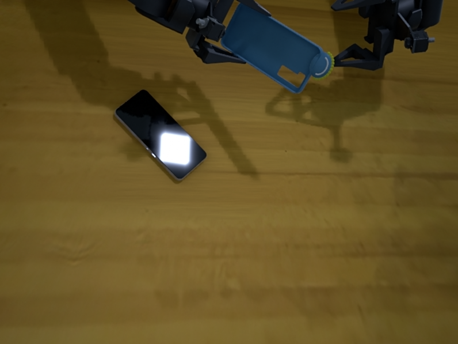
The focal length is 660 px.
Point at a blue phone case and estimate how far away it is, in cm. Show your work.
Position in the image: (255, 34)
Edges: (263, 73), (290, 28)
Size in pixels = √((290 - 263)² + (73 - 28)²) = 52 px
Real size ≈ 8.1 cm
Depth = focal length · real size / size in pixels = 660 · 8.1 / 52 = 102.8 cm
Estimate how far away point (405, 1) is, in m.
1.09
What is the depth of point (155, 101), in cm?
113.0
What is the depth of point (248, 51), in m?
1.07
